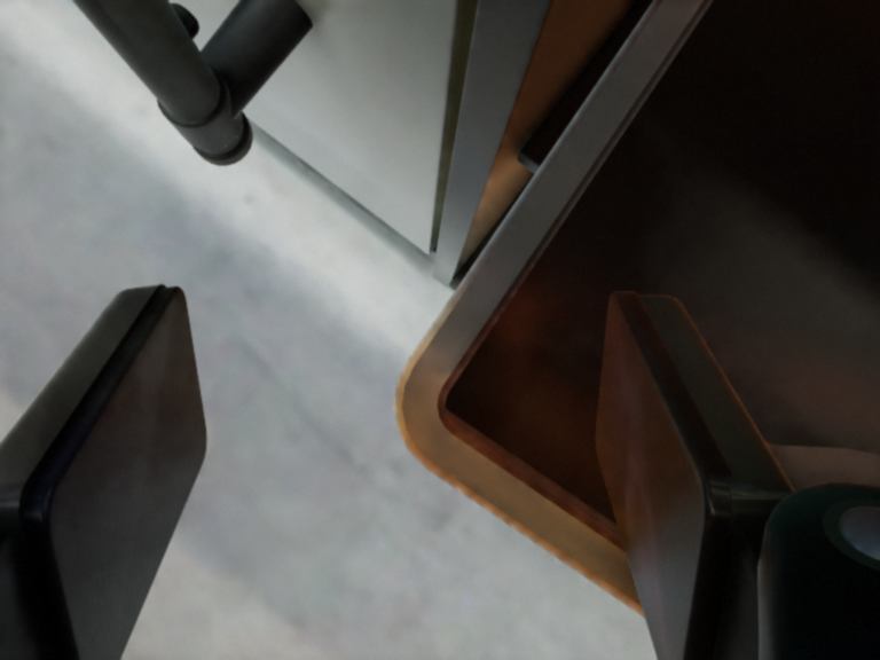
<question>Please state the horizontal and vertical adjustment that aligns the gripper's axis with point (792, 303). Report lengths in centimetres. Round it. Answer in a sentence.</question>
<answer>Go 10 centimeters to the right and 4 centimeters down.</answer>
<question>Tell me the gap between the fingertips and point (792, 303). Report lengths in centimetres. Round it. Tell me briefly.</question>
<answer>Something like 16 centimeters.</answer>
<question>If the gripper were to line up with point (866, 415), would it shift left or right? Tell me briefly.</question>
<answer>Hmm, right.</answer>
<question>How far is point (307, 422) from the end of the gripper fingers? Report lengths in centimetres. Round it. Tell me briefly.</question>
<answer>Estimated at 34 centimeters.</answer>
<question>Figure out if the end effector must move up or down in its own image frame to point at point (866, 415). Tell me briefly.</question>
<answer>Down, in the camera frame.</answer>
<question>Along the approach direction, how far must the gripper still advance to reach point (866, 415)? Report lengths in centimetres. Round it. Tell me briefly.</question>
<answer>10 centimeters along the approach axis.</answer>
